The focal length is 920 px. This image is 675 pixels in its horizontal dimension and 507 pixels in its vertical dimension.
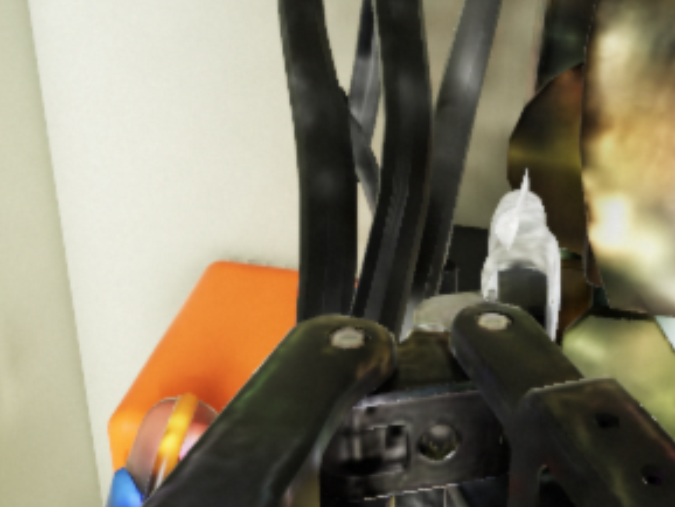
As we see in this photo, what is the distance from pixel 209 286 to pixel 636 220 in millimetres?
217

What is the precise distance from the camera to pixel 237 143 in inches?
15.21

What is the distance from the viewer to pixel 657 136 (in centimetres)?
20.9

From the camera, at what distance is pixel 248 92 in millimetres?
373

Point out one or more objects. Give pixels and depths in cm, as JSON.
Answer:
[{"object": "small black tripod", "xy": [414, 241], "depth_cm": 18.9}]

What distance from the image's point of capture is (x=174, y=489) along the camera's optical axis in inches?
3.67

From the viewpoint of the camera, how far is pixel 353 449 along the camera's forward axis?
0.118m

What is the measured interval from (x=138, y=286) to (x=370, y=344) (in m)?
0.333

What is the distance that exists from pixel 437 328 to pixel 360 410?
0.067 feet

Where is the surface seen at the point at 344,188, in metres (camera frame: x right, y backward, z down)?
(0.002, -0.200, -0.014)

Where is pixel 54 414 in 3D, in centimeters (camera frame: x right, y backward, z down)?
(-12.4, -44.9, 7.2)

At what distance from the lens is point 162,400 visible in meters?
0.325

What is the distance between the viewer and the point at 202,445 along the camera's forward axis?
0.099 metres

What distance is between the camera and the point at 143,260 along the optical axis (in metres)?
0.428
